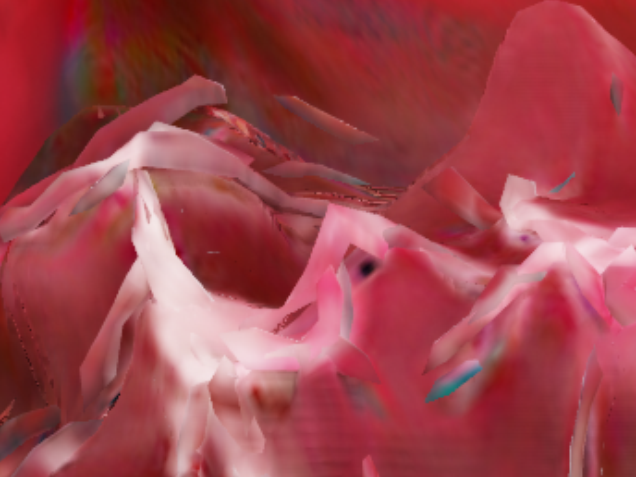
* **foreground pick, point (616, 439) vs point (74, 230):** point (616, 439)
* **point (446, 69) or point (298, 446) farther away:** point (446, 69)
* **point (500, 97) depth (cm):** 22
* **estimated 3D distance, point (74, 230) to point (298, 446) (cm):** 5
* **depth at point (15, 376) (cm):** 24
* **real distance point (616, 439) to point (500, 97) (cm):** 5
